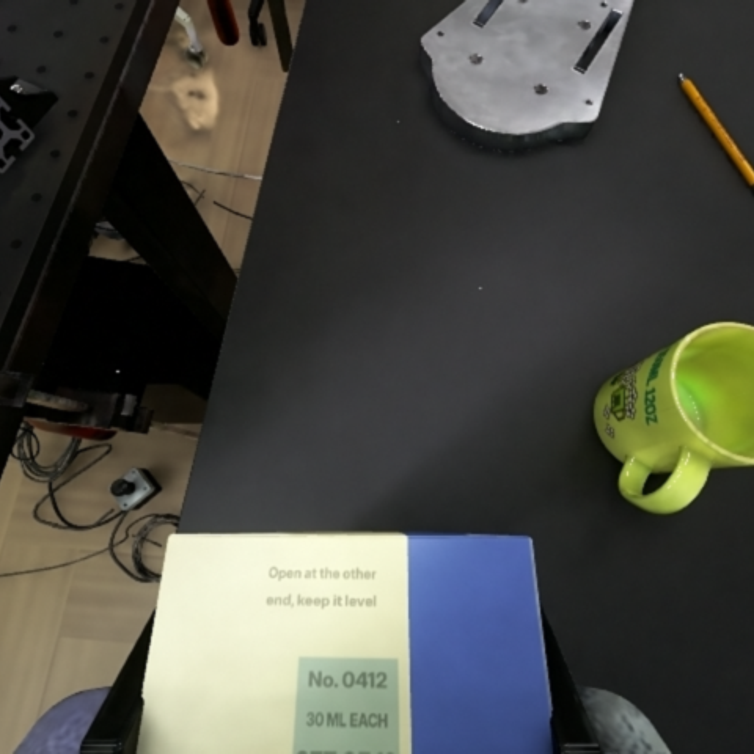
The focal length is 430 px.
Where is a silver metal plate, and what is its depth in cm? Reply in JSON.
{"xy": [516, 49], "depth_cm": 42.4}
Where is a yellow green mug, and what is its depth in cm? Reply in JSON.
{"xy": [726, 404], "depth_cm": 31.1}
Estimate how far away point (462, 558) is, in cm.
8.1
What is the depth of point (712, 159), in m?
0.416
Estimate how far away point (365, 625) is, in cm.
7.8
